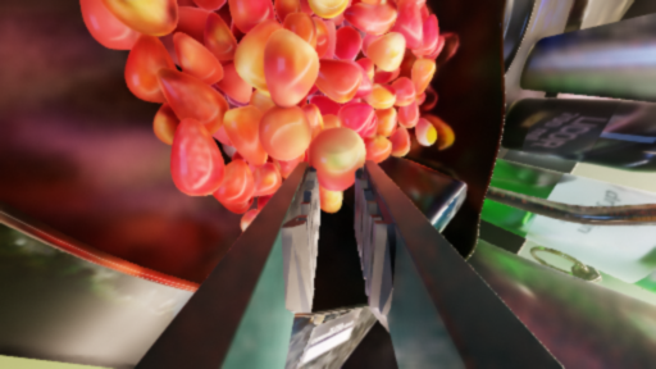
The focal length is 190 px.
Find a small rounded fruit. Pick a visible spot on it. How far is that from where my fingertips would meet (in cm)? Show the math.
Where the fingertips would meet: at (336, 190), depth ≈ 8.0 cm
Small rounded fruit: at (391, 121), depth ≈ 15.8 cm
Forward = object depth - fingertip depth = 15.8 - 8.0 = 7.8 cm
Right of the fingertips ≈ 4.8 cm
Down from the fingertips ≈ -5.4 cm
Straight-line distance = sqrt(forward^2 + right^2 + down^2) = sqrt(7.8^2 + 4.8^2 + (-5.4)^2) = 10.6 cm
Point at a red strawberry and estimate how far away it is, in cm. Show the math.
Position in the image: (274, 126)
Edges: (258, 132), (311, 132)
Apparent size = 311 - 258 = 53 px
Actual size ≈ 2.4 cm
Distance = focal length * actual size / apparent size = 190 * 2.4 / 53 = 8.6 cm
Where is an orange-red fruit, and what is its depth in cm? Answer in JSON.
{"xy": [186, 94], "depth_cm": 7.8}
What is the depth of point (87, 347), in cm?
10.2
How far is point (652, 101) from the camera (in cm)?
23.6
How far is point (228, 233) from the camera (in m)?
0.119
